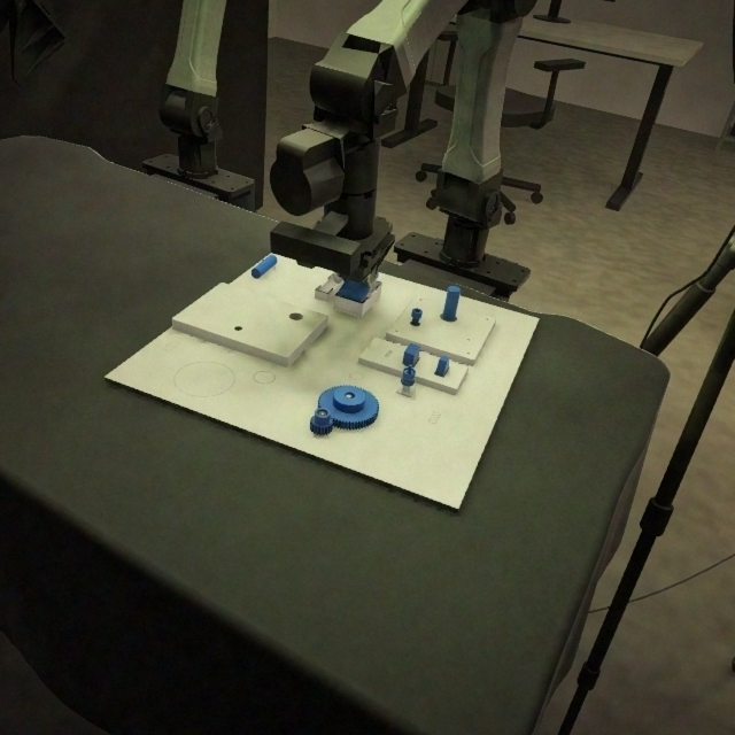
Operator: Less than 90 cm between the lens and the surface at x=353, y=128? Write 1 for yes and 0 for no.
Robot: 1
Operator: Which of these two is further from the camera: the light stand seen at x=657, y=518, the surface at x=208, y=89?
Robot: surface at x=208, y=89
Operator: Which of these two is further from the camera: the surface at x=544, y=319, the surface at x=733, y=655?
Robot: surface at x=733, y=655
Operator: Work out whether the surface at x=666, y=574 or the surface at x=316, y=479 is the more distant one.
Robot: surface at x=666, y=574
